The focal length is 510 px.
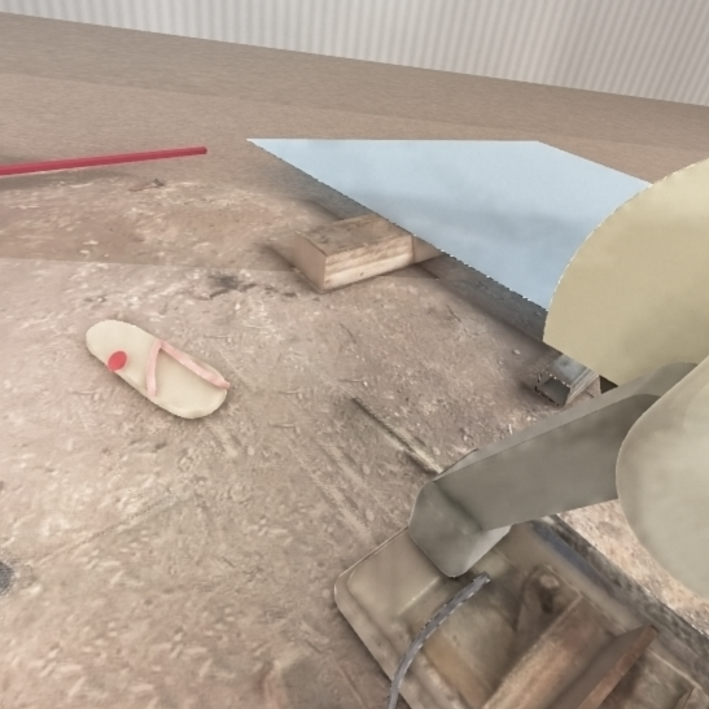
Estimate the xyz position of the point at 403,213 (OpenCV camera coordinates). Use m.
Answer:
(0.114, -0.326, 1.124)

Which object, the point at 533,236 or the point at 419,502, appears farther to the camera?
the point at 533,236

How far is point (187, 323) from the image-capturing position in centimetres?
84.7

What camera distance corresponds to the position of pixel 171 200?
121.1 cm

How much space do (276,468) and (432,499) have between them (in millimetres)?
235

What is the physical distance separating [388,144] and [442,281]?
2.371 feet

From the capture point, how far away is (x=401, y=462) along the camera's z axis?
67.4 cm

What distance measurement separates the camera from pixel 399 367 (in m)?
0.822

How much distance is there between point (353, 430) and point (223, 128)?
1.434 m

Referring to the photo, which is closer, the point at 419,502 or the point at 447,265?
the point at 419,502

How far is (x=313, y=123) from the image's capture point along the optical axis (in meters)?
1.927

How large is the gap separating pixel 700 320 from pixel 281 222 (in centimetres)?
97.7

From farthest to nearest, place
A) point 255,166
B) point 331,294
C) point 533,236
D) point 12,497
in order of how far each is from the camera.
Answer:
point 255,166 → point 533,236 → point 331,294 → point 12,497

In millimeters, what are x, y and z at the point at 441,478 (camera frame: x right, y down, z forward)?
(82, 113, 484)

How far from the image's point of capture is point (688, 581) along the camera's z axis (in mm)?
224

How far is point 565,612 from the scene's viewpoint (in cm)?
48.3

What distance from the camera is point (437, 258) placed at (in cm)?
113.9

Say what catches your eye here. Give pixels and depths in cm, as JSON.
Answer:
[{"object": "brown wooden block", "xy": [359, 243], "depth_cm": 98.3}, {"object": "cream sandal", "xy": [169, 372], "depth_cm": 73.0}, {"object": "large light blue metal sheet", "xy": [493, 202], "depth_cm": 125.0}]
